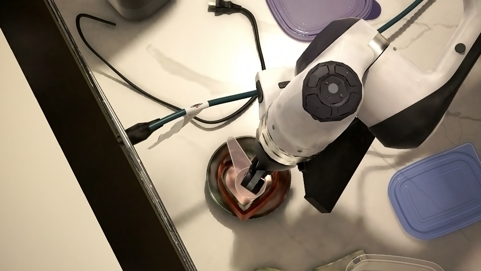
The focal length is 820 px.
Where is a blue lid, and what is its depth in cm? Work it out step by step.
Location: (427, 199)
Endpoints: (427, 157), (454, 230)
Apparent size = √((454 - 427)² + (230 - 157)²) = 78 px
Actual size ≈ 12.3 cm
Distance = focal length × actual size / apparent size = 820 × 12.3 / 78 = 129.3 cm
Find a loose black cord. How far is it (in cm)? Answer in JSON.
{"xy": [101, 20], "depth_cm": 135.9}
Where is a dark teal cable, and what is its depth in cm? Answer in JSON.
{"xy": [184, 112], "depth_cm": 110.9}
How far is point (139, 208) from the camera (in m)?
2.23
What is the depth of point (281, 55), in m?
1.37
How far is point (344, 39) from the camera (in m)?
0.98
